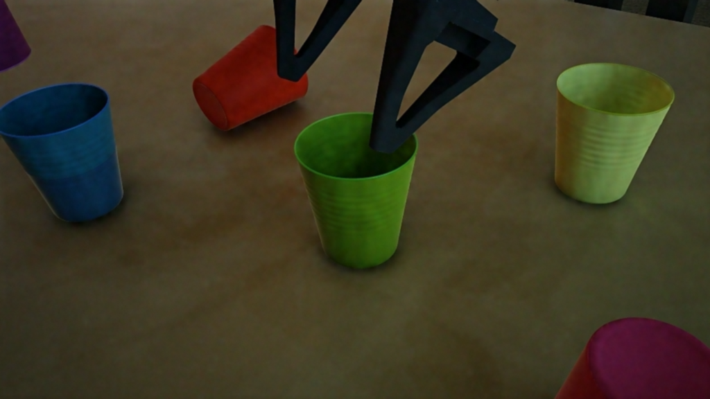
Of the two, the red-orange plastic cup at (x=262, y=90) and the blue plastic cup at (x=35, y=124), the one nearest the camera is the blue plastic cup.
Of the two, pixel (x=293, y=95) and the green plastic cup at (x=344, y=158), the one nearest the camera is the green plastic cup at (x=344, y=158).
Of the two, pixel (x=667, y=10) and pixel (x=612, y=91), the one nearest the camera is pixel (x=612, y=91).
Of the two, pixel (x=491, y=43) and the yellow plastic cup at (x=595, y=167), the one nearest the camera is pixel (x=491, y=43).
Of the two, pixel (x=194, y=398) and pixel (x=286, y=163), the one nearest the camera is pixel (x=194, y=398).
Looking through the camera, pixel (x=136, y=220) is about 450 millimeters away.
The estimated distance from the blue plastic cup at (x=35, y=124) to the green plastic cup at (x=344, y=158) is 236 millimeters.
